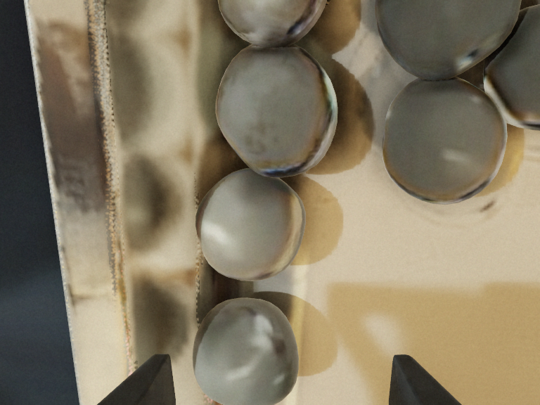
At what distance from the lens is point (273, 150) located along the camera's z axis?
12.1 cm

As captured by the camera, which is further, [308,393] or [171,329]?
[308,393]

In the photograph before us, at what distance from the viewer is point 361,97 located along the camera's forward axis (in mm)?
143

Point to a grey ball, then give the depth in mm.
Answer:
(245, 363), 146 mm

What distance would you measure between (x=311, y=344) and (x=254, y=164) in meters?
0.08

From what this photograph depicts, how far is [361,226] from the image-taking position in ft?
0.52

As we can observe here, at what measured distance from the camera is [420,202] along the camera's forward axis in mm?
156

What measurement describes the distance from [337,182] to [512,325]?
0.239 feet

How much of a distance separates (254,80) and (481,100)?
0.161ft

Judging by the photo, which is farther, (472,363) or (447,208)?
(472,363)

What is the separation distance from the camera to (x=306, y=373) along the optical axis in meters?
0.18

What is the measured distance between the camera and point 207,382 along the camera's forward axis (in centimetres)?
14.9

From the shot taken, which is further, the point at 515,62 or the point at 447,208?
the point at 447,208

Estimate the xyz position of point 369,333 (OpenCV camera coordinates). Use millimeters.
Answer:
(31, 41, 176)

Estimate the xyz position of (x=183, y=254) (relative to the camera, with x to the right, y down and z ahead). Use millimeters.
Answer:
(-23, 14, 151)

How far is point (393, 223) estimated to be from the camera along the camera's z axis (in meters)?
0.16

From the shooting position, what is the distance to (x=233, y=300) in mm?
160
